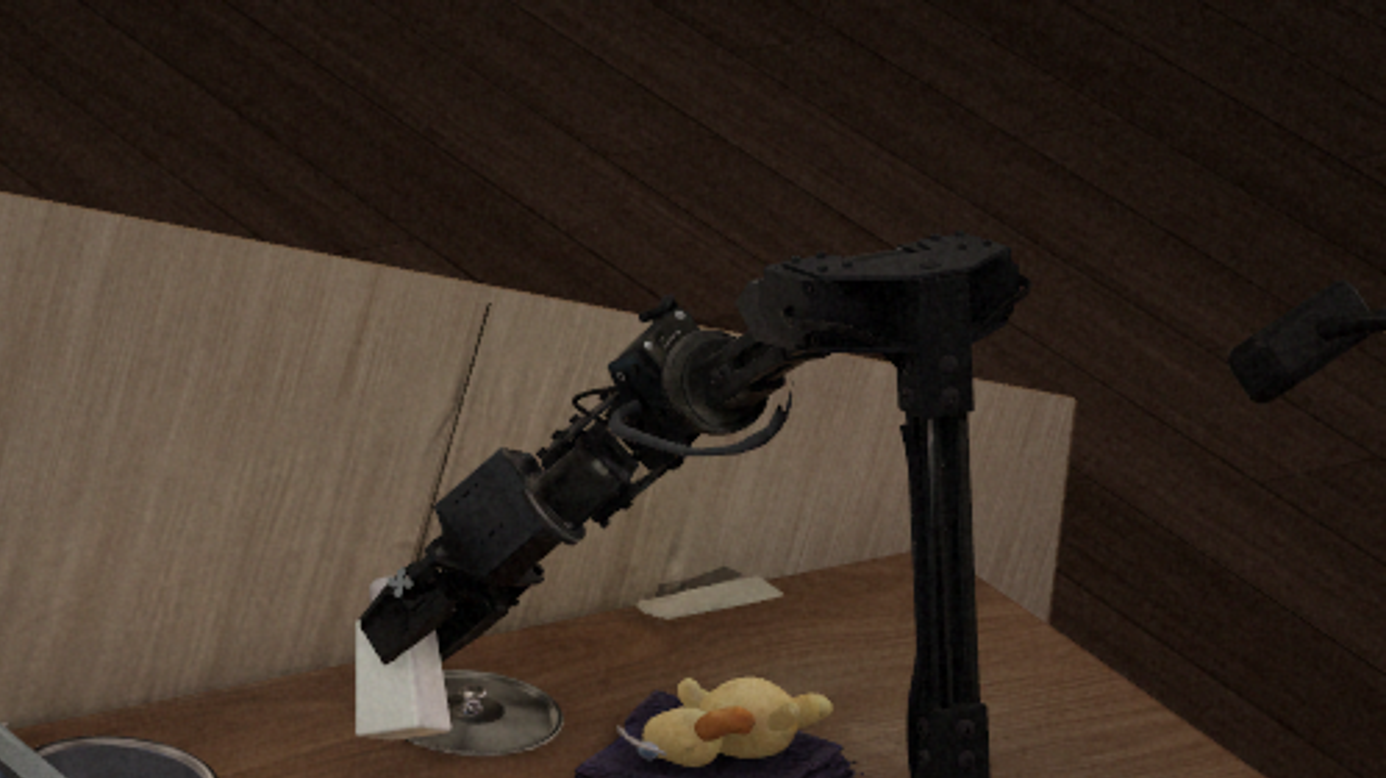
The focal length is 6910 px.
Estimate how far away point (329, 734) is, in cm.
336.0
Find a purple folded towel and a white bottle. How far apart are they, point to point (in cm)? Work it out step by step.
Purple folded towel: pixel (620, 776), depth ≈ 332.2 cm
White bottle: pixel (398, 698), depth ≈ 321.3 cm
Difference across the image ≈ 11.3 cm
Depth difference = 332.2 - 321.3 = 10.9 cm
Total distance = √(difference across the image² + depth difference²) = √(11.3² + 10.9²) = 15.7 cm
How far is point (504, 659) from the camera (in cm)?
344.8
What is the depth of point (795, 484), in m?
3.540
